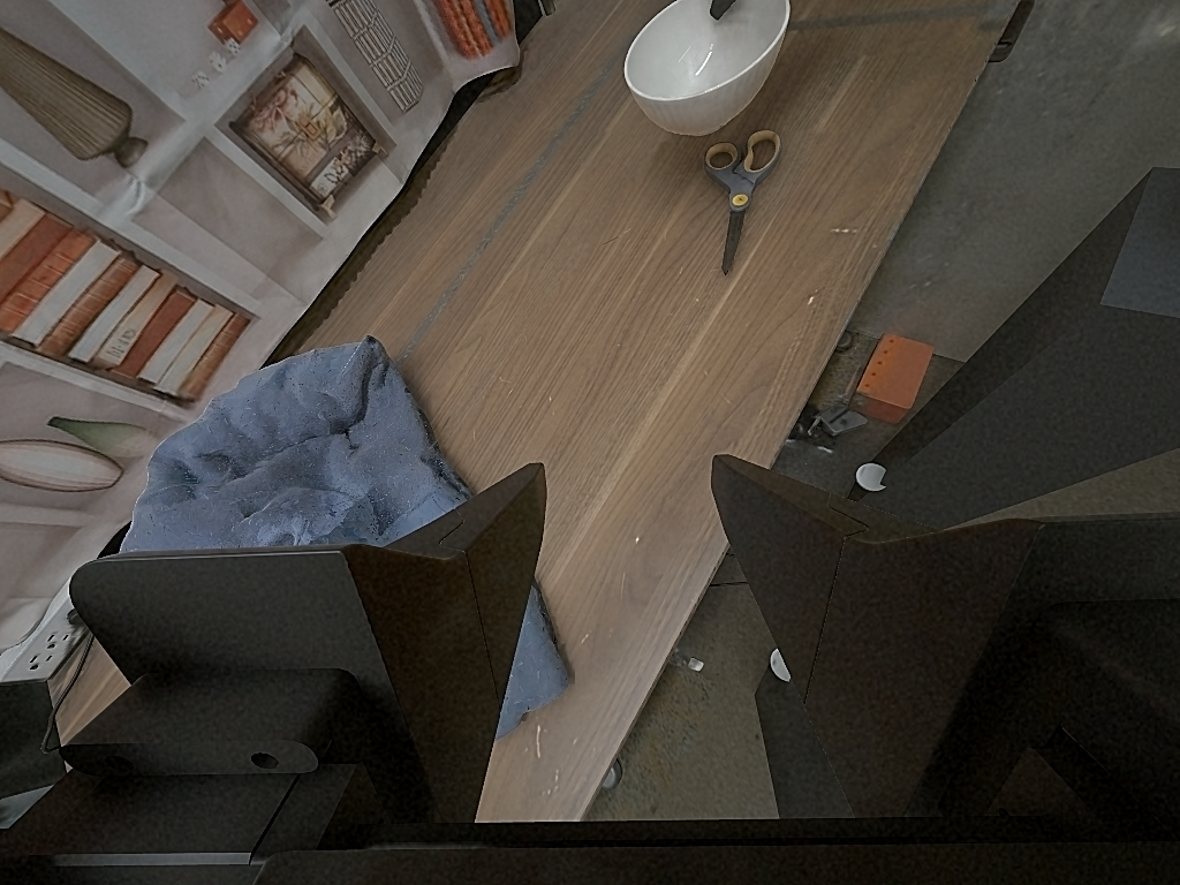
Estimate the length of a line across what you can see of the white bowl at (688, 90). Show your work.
True size: about 13.3 cm
Edge pixels: (624, 67), (771, 67)
Size in the image = 771 - 624 = 147 px
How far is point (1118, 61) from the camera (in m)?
0.535
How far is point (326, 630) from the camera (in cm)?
3.9
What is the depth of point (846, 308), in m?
0.356
